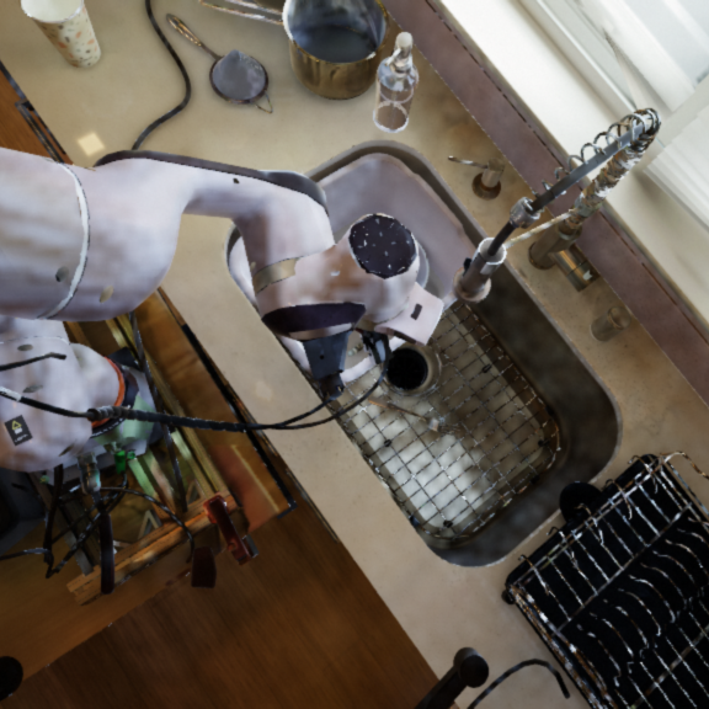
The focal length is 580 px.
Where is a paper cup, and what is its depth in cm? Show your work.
Pixel: (68, 14)
Edges: (48, 39), (84, 8)
Size in pixels = sqrt((84 - 48)^2 + (39 - 8)^2) = 48 px
Real size: about 7.8 cm
Distance = focal length * real size / size in pixels = 580 * 7.8 / 48 = 94.2 cm
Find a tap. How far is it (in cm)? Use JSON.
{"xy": [558, 245], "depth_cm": 92.5}
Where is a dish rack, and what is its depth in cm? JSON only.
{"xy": [703, 618], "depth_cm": 88.1}
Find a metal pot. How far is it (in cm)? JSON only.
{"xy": [341, 69], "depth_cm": 94.5}
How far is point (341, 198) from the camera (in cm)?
108.3
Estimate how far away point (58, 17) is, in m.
0.937
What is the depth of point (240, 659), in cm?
160.4
